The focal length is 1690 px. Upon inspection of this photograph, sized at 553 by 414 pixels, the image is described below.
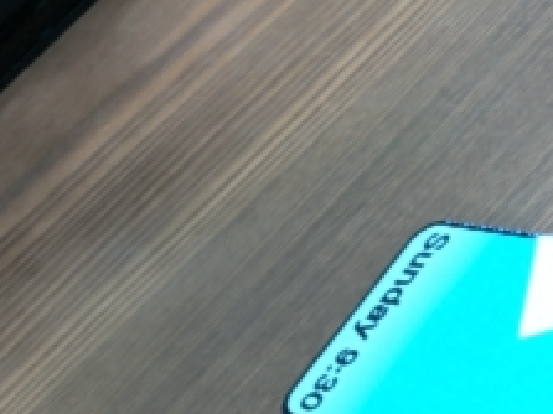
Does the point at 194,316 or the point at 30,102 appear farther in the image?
the point at 30,102

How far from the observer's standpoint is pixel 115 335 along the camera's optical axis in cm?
53.0

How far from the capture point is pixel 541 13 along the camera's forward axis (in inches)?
20.49

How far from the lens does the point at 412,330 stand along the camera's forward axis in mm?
426

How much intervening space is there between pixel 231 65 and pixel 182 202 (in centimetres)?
7.7

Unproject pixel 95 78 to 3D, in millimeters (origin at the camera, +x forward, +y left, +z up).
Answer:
(694, 74, 53)

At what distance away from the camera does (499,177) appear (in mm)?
469

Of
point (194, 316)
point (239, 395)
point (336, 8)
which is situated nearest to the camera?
point (239, 395)

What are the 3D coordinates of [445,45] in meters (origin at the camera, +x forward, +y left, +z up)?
(0.541, -0.054, 0.051)

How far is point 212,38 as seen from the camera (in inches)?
25.73

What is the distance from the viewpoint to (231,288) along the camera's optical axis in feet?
1.671

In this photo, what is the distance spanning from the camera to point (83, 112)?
26.57 inches

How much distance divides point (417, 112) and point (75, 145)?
0.596 feet

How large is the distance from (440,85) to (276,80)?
8.6 cm

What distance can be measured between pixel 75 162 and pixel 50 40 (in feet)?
0.401

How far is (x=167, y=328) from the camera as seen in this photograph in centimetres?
51.5
